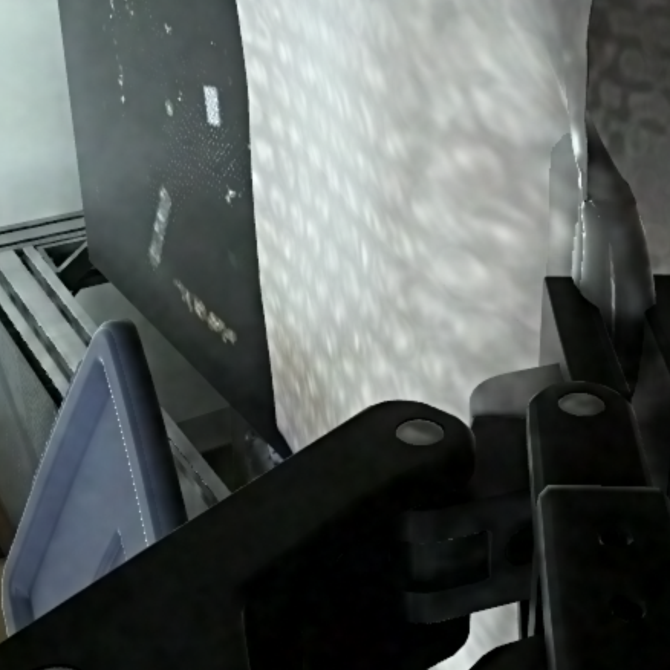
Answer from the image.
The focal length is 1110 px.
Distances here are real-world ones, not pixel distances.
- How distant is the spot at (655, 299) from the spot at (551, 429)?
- 1.7 inches
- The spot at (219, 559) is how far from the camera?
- 4.0 inches
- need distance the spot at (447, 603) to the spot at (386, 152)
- 3.8 inches
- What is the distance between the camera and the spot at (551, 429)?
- 4.7 inches
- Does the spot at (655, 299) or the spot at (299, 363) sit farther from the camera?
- the spot at (299, 363)
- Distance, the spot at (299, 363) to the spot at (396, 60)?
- 4.6 inches
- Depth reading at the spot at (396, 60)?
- 7.2 inches
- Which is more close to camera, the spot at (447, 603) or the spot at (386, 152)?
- the spot at (447, 603)
